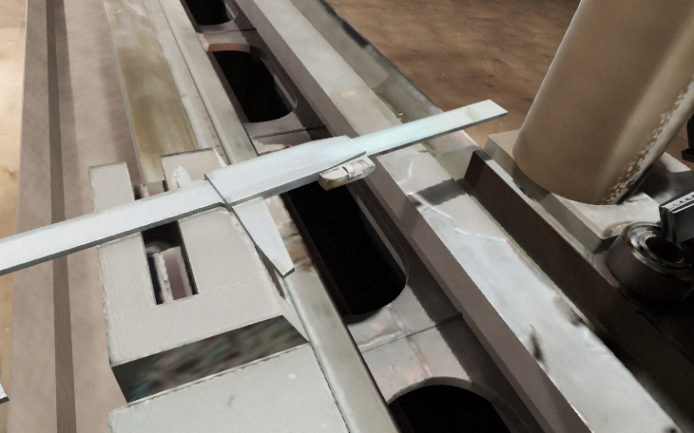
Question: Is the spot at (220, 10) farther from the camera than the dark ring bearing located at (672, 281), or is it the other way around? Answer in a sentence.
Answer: I think the spot at (220, 10).

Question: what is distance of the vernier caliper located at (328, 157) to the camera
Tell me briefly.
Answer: Approximately 0.274 metres.

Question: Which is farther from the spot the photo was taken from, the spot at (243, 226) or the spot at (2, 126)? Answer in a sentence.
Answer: The spot at (2, 126), it's more distant.

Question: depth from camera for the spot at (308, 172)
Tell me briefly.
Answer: Looks like 0.261 metres.

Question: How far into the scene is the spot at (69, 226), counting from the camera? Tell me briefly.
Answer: About 0.218 metres.

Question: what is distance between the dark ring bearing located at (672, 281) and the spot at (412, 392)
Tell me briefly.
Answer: About 0.326 metres.

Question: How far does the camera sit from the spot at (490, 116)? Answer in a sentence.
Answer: Its depth is about 0.334 metres.

